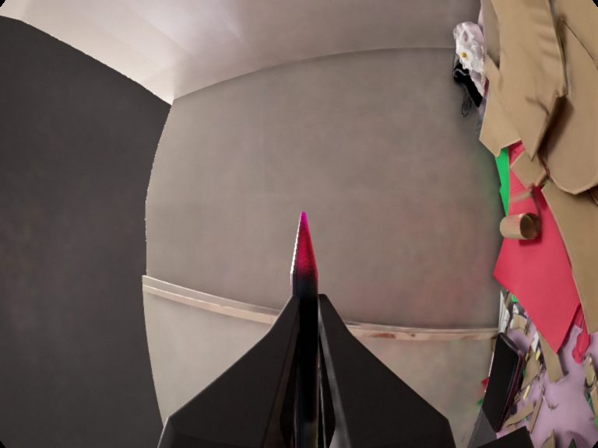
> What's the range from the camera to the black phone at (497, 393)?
About 253 millimeters
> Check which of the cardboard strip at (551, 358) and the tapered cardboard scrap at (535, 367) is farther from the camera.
The tapered cardboard scrap
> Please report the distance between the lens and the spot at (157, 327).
About 619 millimeters
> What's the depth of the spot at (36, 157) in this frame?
About 910 millimeters
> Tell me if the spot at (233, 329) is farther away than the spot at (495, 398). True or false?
True
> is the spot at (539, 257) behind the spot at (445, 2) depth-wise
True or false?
False
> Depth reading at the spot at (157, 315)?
About 620 millimeters
